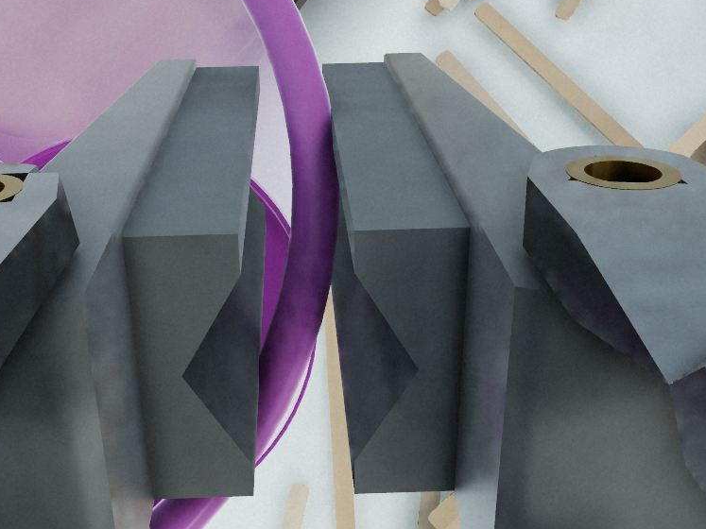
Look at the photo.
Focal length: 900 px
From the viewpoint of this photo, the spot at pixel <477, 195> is 61 mm away.
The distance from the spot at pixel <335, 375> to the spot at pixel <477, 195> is 200 mm.
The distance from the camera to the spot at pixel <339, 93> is 94 mm.
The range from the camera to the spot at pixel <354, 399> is 71 mm.
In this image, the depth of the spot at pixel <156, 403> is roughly 62 mm.
